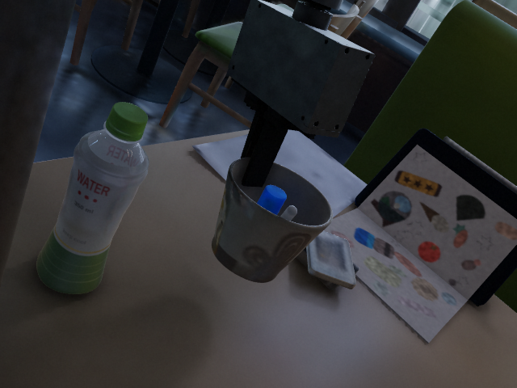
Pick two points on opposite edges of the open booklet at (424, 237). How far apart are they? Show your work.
Actual size ~ 21.8 cm
Opposite edges: (373, 191), (478, 287)
Size in pixels = sqrt((478 - 373)**2 + (287 - 191)**2) = 142 px
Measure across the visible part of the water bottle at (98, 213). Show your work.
Actual size ~ 5.3 cm
Opposite edges: (63, 198), (120, 222)
Size in pixels = sqrt((120 - 63)**2 + (222 - 198)**2) = 62 px
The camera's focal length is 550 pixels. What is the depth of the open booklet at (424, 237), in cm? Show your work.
Depth = focal length * actual size / size in pixels = 550 * 21.8 / 142 = 84.4 cm
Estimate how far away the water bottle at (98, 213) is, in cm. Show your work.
Depth = focal length * actual size / size in pixels = 550 * 5.3 / 62 = 47.0 cm
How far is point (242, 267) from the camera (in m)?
0.555
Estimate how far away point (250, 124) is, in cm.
218.1
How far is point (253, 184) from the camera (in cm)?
58.6
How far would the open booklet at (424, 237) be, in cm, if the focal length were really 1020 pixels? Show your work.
Depth = focal length * actual size / size in pixels = 1020 * 21.8 / 142 = 156.6 cm
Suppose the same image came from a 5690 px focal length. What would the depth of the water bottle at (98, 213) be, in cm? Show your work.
Depth = focal length * actual size / size in pixels = 5690 * 5.3 / 62 = 486.4 cm
